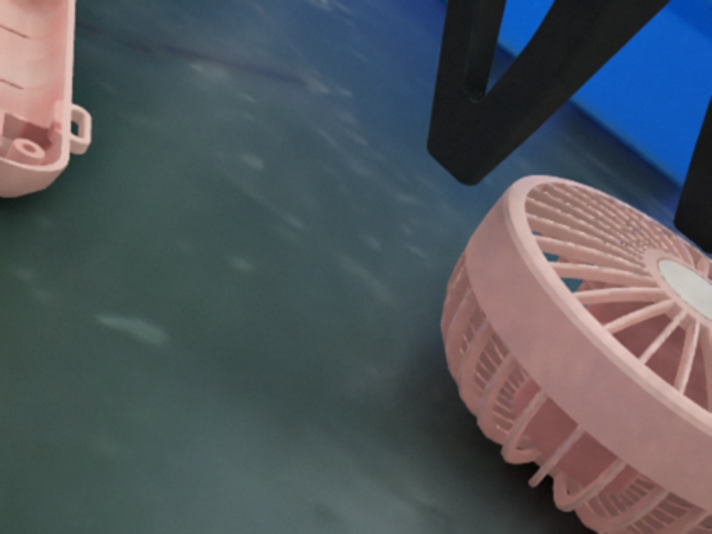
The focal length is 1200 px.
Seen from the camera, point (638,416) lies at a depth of 8.3 inches.
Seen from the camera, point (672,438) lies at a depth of 8.3 inches.
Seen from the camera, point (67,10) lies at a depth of 10.9 inches.
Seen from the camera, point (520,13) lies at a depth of 20.0 inches.
